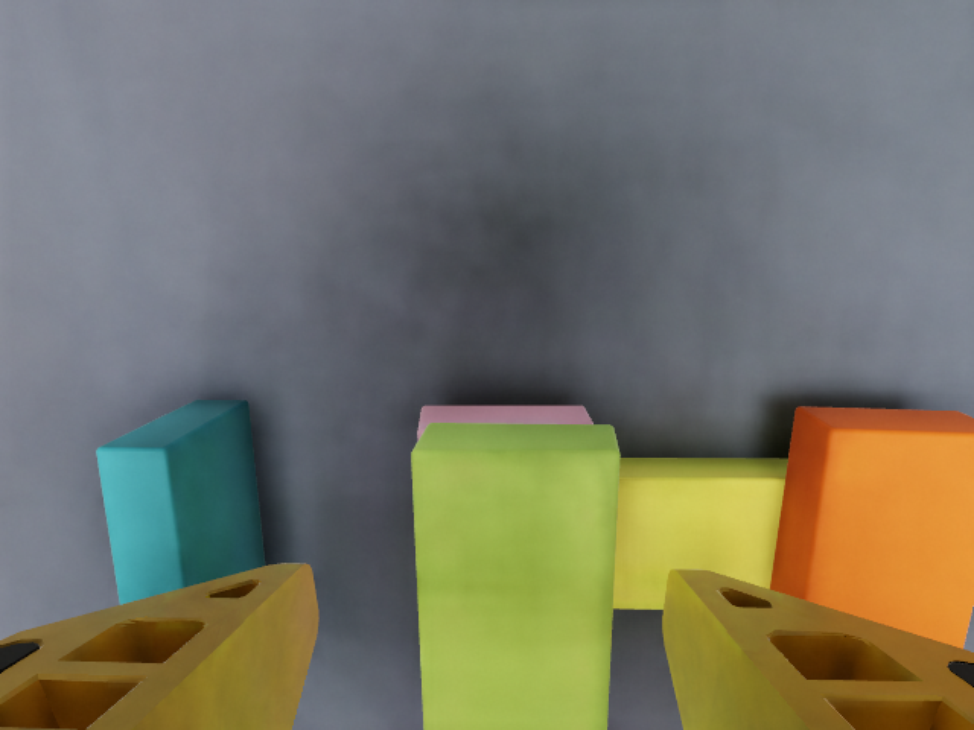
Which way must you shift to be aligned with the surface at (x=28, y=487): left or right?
left
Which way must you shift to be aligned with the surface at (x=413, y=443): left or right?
left
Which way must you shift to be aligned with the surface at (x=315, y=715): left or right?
left
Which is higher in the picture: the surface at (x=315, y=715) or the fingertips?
The fingertips.
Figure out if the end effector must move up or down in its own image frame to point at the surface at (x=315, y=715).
down
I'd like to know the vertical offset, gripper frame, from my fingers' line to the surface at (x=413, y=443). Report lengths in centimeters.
0.4 up
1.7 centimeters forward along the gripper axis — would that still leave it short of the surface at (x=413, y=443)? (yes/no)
Yes.
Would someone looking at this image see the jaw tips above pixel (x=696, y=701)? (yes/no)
Yes.
